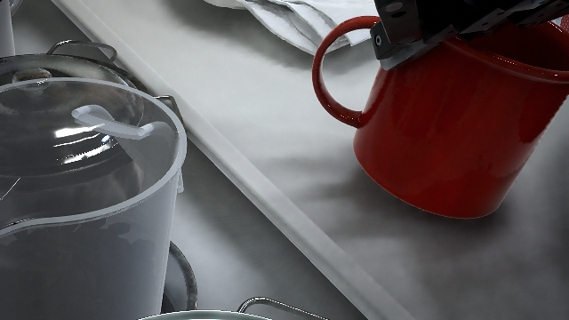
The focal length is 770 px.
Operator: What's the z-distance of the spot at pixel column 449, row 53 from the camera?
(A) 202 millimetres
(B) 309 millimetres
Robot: (B) 309 millimetres
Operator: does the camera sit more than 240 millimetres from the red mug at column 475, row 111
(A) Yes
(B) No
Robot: (A) Yes
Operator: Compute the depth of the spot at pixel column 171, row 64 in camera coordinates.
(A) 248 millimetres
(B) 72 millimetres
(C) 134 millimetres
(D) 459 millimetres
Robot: (D) 459 millimetres
